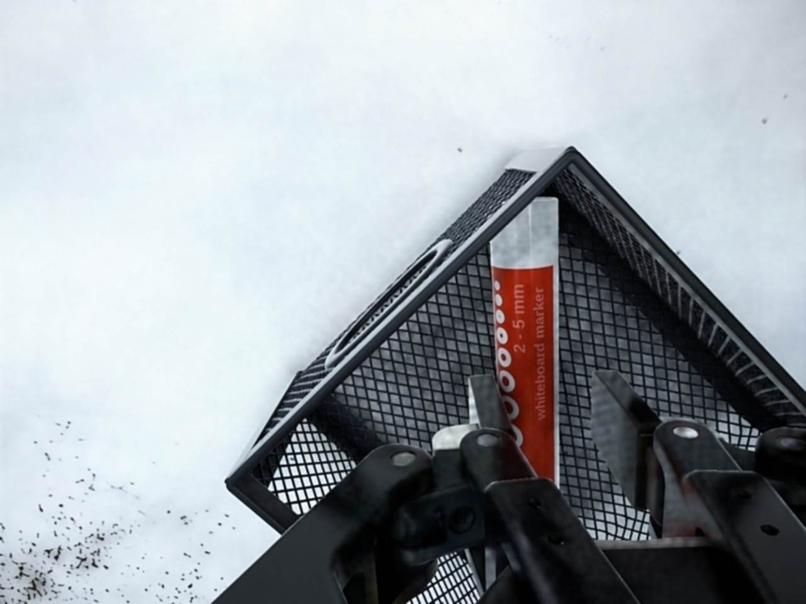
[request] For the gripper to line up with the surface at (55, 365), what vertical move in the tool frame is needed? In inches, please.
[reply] Up 0.2 inches
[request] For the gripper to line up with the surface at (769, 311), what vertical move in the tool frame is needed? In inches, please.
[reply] Up 1.0 inches
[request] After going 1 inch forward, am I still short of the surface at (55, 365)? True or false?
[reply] False
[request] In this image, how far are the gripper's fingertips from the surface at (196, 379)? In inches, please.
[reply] 4.3 inches
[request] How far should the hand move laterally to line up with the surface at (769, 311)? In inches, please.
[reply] Right 2.7 inches
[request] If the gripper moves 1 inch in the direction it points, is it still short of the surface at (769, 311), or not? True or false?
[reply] False
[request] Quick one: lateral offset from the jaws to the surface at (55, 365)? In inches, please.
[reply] Left 6.0 inches
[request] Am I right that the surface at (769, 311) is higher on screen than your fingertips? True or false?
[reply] True
